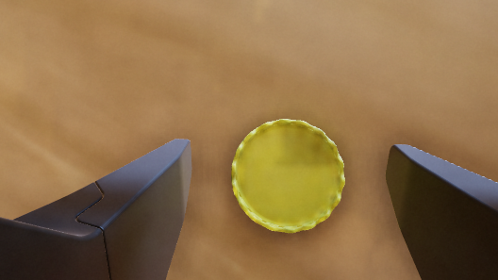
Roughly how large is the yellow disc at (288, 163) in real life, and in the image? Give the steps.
True size ≈ 3.2 cm
Endpoints: (288, 118), (288, 232)
Apparent size = 232 - 118 = 114 px
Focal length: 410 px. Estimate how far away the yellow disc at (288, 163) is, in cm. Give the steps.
Depth = focal length · true size / apparent size = 410 · 3.2 / 114 = 11.5 cm
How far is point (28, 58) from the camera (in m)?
0.13
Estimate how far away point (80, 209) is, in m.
0.06
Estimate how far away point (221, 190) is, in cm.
12.2
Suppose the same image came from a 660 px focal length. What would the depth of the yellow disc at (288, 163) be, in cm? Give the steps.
Depth = focal length · true size / apparent size = 660 · 3.2 / 114 = 18.5 cm
